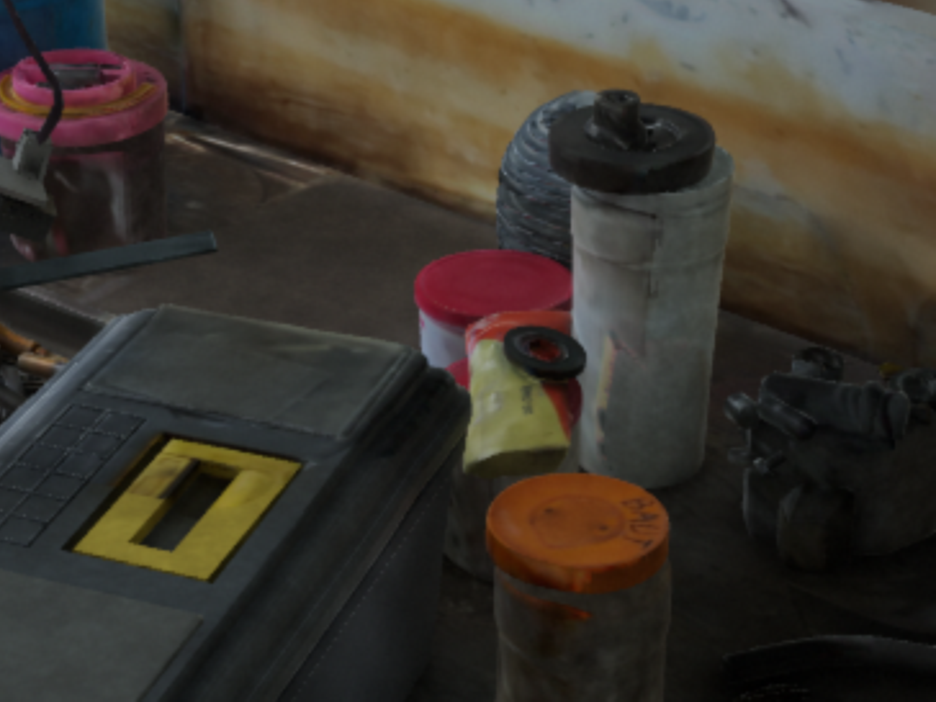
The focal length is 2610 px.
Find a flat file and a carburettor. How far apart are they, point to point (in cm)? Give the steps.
Flat file: at (127, 261), depth ≈ 180.6 cm
Carburettor: at (870, 438), depth ≈ 163.2 cm
Offset in the image plane ≈ 48.7 cm
Depth offset = 180.6 − 163.2 = 17.4 cm
Straight-line distance = √(offset in the image plane² + depth offset²) = √(48.7² + 17.4²) = 51.7 cm
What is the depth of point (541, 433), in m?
1.541
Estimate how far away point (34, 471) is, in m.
1.385
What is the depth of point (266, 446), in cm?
140.5
